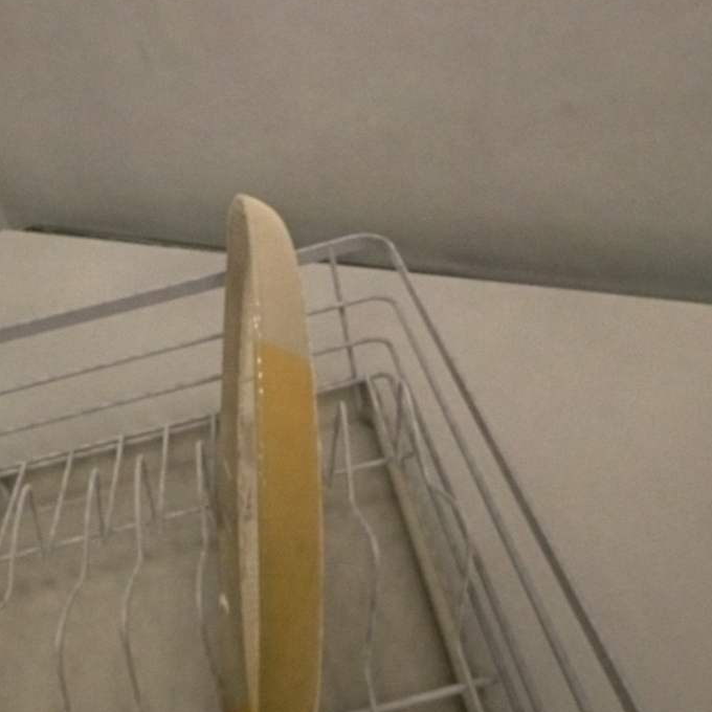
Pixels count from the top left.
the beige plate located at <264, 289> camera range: 16.2 centimetres
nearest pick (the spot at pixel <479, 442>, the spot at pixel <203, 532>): The spot at pixel <203, 532>
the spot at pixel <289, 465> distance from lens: 14.9 centimetres
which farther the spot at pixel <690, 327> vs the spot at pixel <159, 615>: The spot at pixel <690, 327>
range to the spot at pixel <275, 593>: 14.6 centimetres
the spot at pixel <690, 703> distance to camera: 31.1 centimetres
